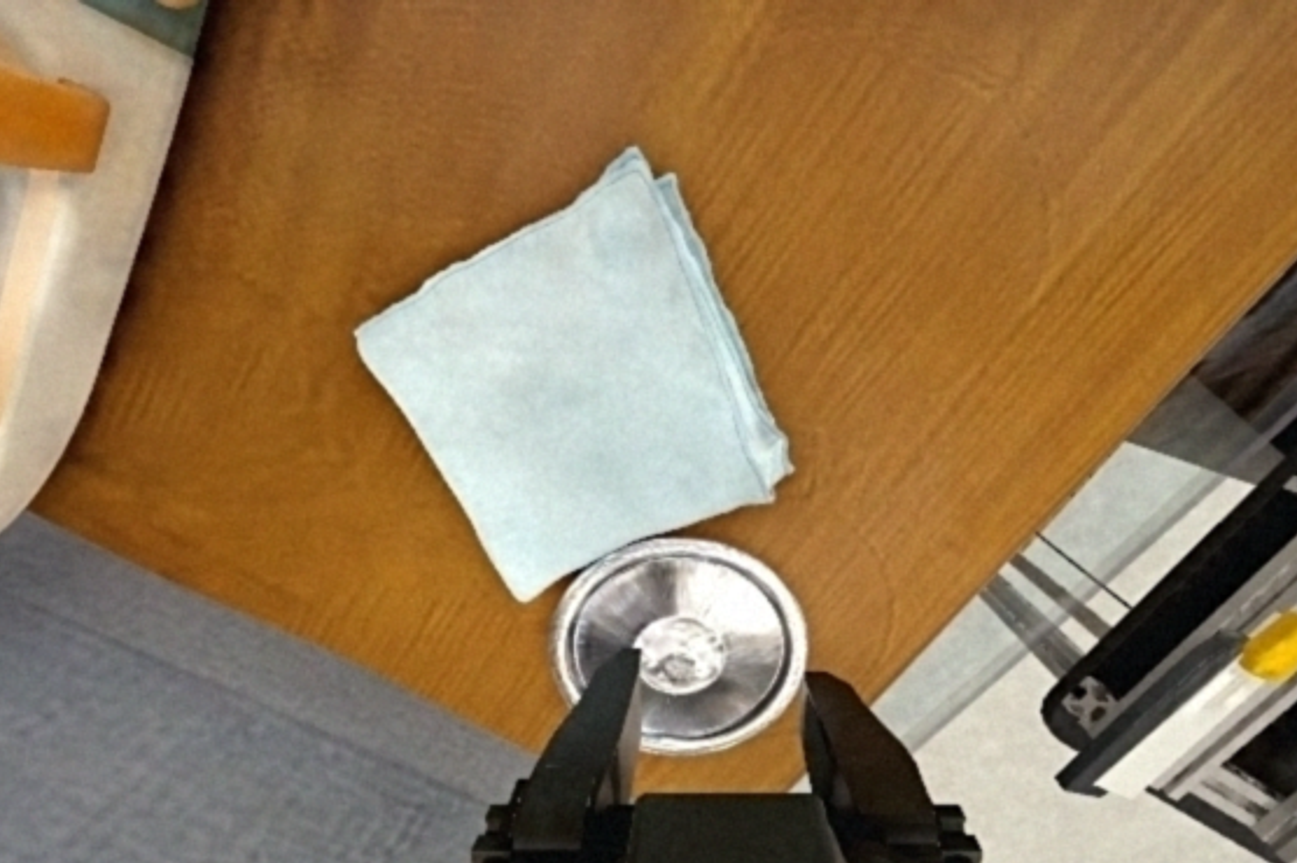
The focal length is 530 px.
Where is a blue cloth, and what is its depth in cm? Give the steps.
Location: (668, 425)
Edges: (501, 240), (684, 526)
Span in the image = sqrt((684 - 501)^2 + (526 - 240)^2) = 340 px
True span: about 10.3 cm
Depth = focal length * true span / span in the image = 530 * 10.3 / 340 = 16.1 cm
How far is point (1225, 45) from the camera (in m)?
0.148
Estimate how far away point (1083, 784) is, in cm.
23.6
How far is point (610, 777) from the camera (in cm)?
11.3
